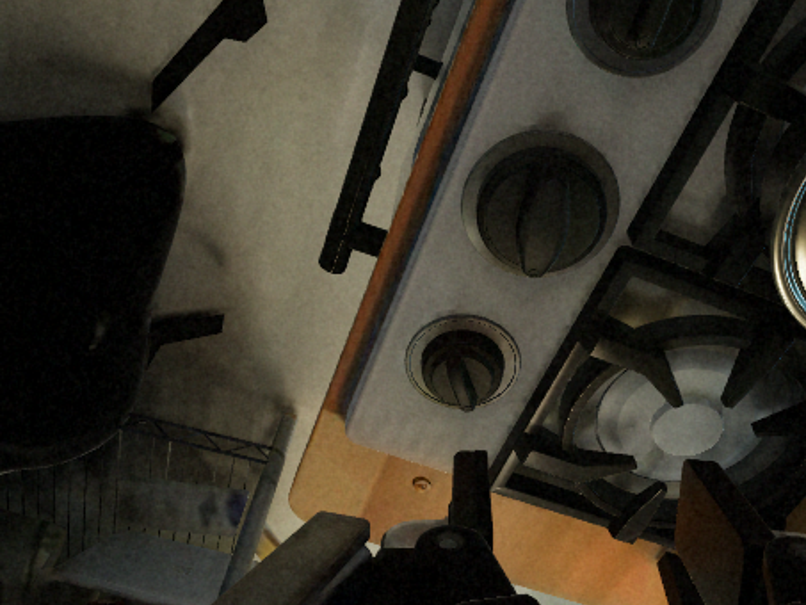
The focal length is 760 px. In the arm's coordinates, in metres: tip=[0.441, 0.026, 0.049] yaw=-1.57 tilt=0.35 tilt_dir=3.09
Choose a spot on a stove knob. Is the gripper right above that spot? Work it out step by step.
Stove knob: at (468, 354)
Where the gripper would land: (549, 239)
Gap right in the picture ~ -0.027 m
Gap up in the picture ~ -0.060 m
Picture right, in the arm's axes = (cos(yaw), sin(yaw)) = (cos(-1.57), sin(-1.57)) = (0.001, -1.000)
Picture up, in the arm's axes = (-sin(yaw), cos(yaw)) = (1.000, 0.001)
Move = gap right * picture right + gap up * picture up = -0.027 * (0.001, -1.000) + (-0.060) * (1.000, 0.001) = (-0.060, 0.027) m
Target = tip + move = (0.441, 0.026) + (-0.060, 0.027) = (0.381, 0.053) m
Length of the move = sqrt((-0.060)**2 + 0.027**2) = 0.066 m
Lined up (within 0.02 m)? 0.066 >= 0.02, so no
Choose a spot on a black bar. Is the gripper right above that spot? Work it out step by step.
Black bar: at (353, 230)
Where the gripper would land: (549, 239)
Gap right in the picture ~ -0.088 m
Gap up in the picture ~ -0.051 m
Picture right, in the arm's axes = (cos(yaw), sin(yaw)) = (cos(-1.57), sin(-1.57)) = (0.001, -1.000)
Picture up, in the arm's axes = (-sin(yaw), cos(yaw)) = (1.000, 0.001)
Move = gap right * picture right + gap up * picture up = -0.088 * (0.001, -1.000) + (-0.051) * (1.000, 0.001) = (-0.051, 0.088) m
Target = tip + move = (0.441, 0.026) + (-0.051, 0.088) = (0.390, 0.114) m
Length of the move = sqrt((-0.051)**2 + 0.088**2) = 0.102 m
Lined up (within 0.02 m)? 0.102 >= 0.02, so no
